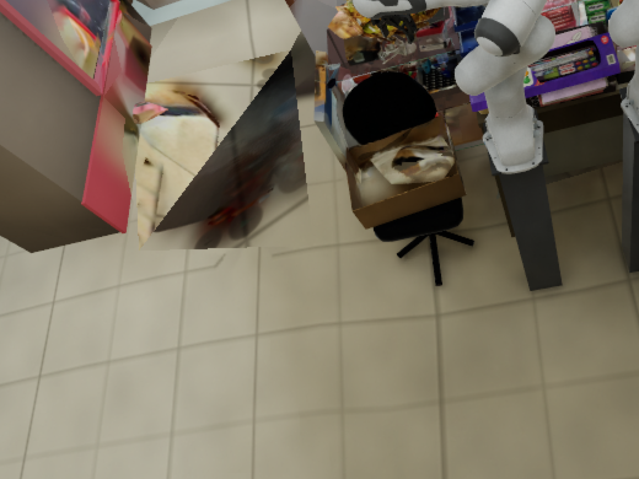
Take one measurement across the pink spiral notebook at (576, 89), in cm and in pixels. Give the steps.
Physical size ~ 20.4 cm
Edges: (542, 99), (605, 82)
Size in the image = sqrt((605 - 542)**2 + (99 - 82)**2) = 65 px
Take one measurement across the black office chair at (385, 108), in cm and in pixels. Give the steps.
Physical size ~ 35.7 cm
Edges: (346, 129), (425, 89)
Size in the image = sqrt((425 - 346)**2 + (129 - 89)**2) = 89 px
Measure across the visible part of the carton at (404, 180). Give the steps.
Physical size ~ 33.7 cm
Edges: (389, 136), (415, 212)
Size in the image = sqrt((415 - 389)**2 + (212 - 136)**2) = 80 px
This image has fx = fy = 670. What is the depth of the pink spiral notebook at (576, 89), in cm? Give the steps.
Depth = focal length * physical size / size in the image = 670 * 20.4 / 65 = 210.3 cm
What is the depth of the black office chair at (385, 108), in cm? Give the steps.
Depth = focal length * physical size / size in the image = 670 * 35.7 / 89 = 268.8 cm
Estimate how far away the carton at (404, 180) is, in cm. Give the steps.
Depth = focal length * physical size / size in the image = 670 * 33.7 / 80 = 282.2 cm
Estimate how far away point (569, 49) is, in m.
2.241
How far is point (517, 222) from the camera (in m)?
2.443
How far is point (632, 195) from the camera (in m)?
2.335
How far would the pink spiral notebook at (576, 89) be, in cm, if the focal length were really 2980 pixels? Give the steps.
Depth = focal length * physical size / size in the image = 2980 * 20.4 / 65 = 935.3 cm
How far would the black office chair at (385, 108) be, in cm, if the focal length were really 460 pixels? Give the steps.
Depth = focal length * physical size / size in the image = 460 * 35.7 / 89 = 184.5 cm
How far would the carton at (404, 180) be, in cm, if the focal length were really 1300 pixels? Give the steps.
Depth = focal length * physical size / size in the image = 1300 * 33.7 / 80 = 547.6 cm
